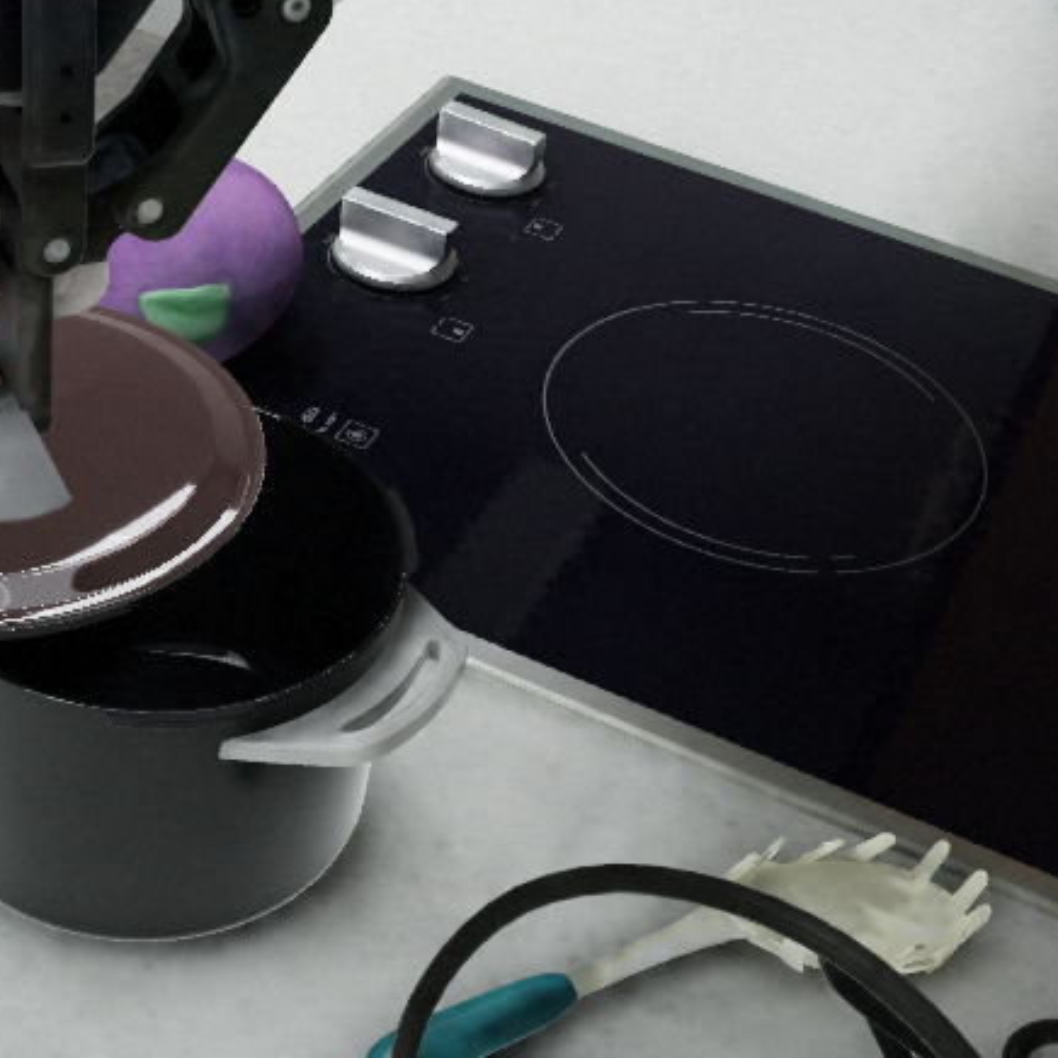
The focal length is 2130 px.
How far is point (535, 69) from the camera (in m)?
0.859
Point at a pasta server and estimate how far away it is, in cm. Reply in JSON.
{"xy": [908, 933], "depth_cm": 51.5}
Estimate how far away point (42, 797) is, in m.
0.457
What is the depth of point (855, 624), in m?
0.603
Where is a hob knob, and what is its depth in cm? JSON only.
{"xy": [491, 149], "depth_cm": 76.7}
